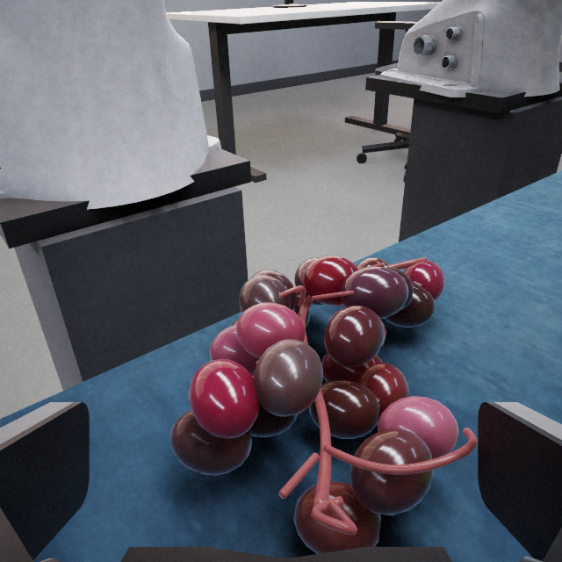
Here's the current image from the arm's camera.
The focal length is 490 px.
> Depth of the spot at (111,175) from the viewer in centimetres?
around 30.2 cm
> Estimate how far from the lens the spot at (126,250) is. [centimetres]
around 32.1 cm
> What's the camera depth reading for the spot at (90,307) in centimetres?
around 32.1 cm
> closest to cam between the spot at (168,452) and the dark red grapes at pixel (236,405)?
the dark red grapes at pixel (236,405)
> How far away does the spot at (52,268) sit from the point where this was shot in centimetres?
around 29.6 cm
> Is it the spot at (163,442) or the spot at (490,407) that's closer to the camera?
the spot at (490,407)
